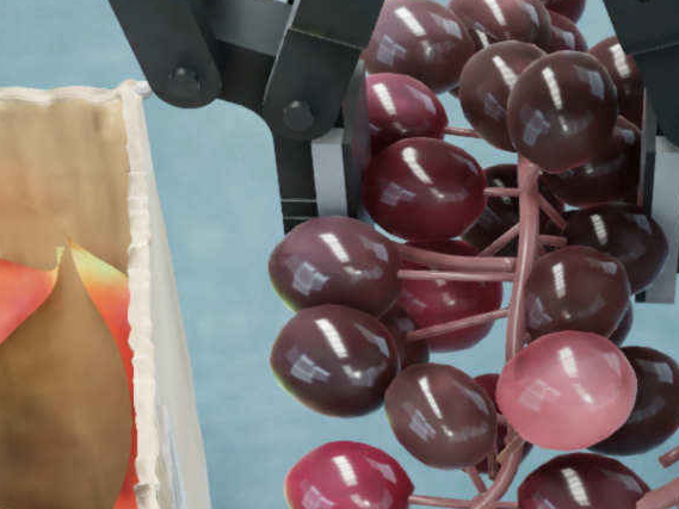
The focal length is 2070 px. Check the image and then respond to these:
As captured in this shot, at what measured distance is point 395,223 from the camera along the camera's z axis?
349 millimetres

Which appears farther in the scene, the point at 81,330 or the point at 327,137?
the point at 81,330

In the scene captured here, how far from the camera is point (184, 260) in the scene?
682 mm

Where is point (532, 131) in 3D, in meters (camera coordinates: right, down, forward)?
(0.032, -0.020, 0.339)

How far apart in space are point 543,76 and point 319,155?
39 millimetres

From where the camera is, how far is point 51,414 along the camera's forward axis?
0.552 meters

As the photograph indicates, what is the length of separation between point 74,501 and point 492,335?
0.485 feet

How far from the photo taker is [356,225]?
340 millimetres

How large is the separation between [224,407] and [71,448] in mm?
80

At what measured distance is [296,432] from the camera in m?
0.621

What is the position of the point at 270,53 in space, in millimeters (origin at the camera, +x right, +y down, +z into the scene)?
(-11, -32, 332)

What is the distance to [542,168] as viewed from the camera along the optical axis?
34.4 cm

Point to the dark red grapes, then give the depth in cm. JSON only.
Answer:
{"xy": [388, 287], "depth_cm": 33.7}

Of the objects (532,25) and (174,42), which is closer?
(174,42)

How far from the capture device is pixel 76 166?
503 mm

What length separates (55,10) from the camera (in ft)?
2.603

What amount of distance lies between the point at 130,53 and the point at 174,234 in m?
0.106

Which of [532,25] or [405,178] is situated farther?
[532,25]
